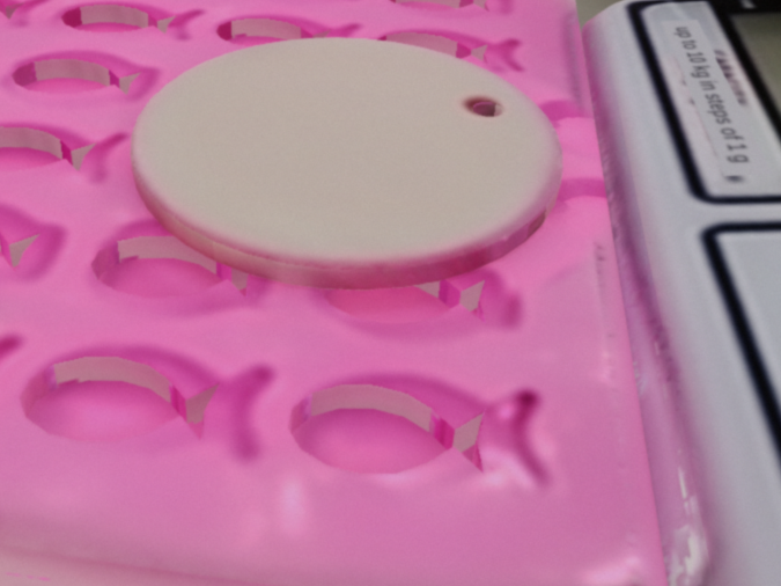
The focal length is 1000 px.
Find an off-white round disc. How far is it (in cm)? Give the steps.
Pixel: (231, 159)
Edges: (130, 155), (562, 171)
Apparent size = √((562 − 130)² + (171 − 155)²) = 432 px
Real size ≈ 6.2 cm
Depth = focal length × real size ÷ apparent size = 1000 × 6.2 ÷ 432 = 14.4 cm
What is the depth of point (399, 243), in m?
0.128
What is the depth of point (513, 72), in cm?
17.7
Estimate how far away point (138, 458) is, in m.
0.103
